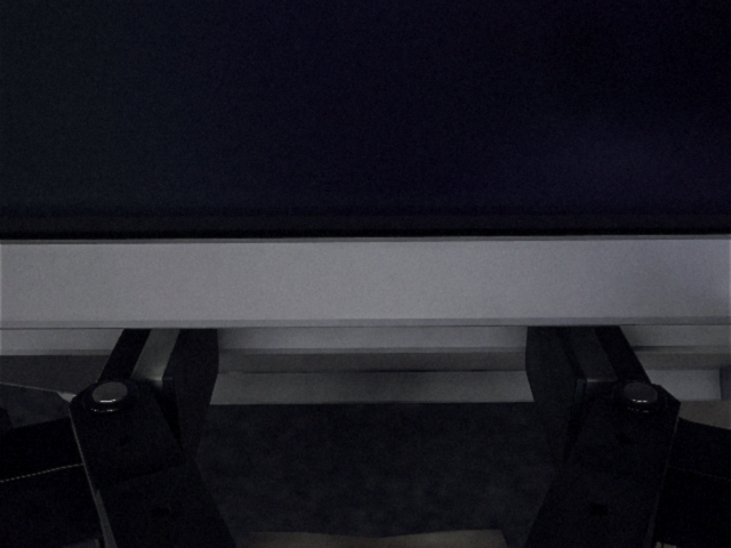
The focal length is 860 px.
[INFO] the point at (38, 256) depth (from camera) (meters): 0.137
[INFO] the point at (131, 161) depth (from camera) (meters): 0.155
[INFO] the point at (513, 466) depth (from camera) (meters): 0.982
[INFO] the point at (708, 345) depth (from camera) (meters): 0.175
